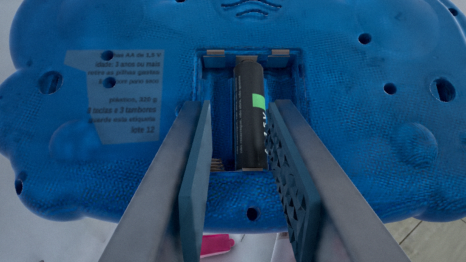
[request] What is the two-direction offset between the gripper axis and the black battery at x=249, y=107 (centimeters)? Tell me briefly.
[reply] Shift 0.5 cm right and 0.1 cm up.
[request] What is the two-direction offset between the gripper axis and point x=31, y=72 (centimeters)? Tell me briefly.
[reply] Shift 9.0 cm left and 1.4 cm up.
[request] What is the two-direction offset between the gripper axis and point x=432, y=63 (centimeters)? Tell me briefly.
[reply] Shift 9.0 cm right and 1.6 cm up.
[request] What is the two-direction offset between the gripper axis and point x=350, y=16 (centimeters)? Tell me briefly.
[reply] Shift 5.6 cm right and 3.6 cm up.
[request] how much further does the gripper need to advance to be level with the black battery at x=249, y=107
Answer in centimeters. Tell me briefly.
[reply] The black battery at x=249, y=107: 1.7 cm.
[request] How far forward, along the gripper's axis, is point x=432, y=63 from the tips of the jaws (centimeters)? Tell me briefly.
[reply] Close to 3.3 cm.
